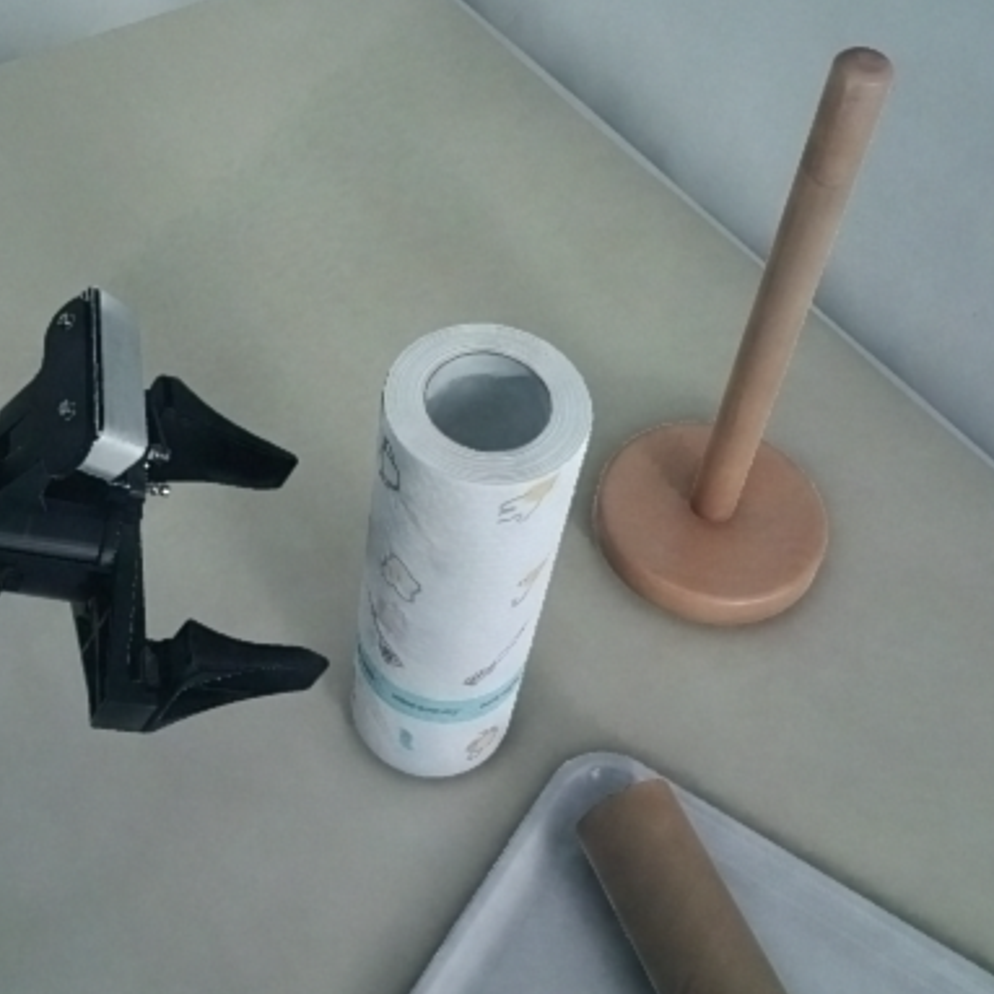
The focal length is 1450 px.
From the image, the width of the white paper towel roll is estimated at 7.7 cm.
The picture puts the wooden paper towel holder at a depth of 77.8 cm.
